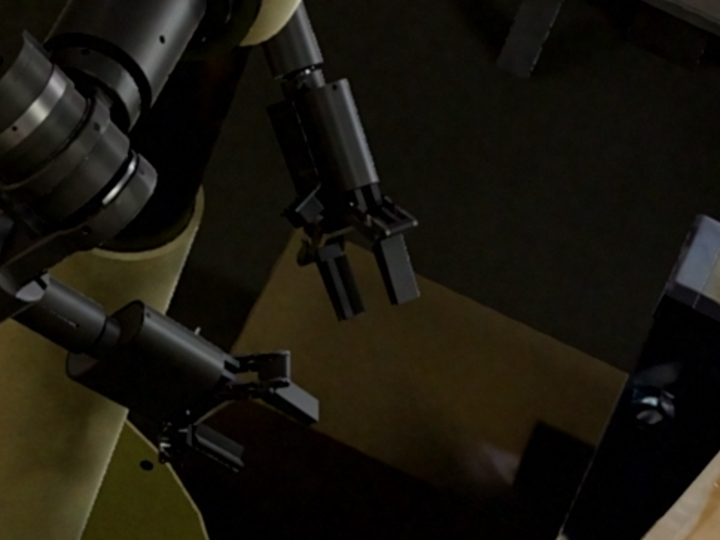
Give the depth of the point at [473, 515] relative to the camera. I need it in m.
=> approx. 5.29 m
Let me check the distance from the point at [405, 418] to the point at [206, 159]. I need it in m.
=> approx. 0.99 m
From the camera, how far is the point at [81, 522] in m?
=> approx. 4.76 m
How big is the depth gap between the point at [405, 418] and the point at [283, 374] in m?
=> approx. 0.92 m
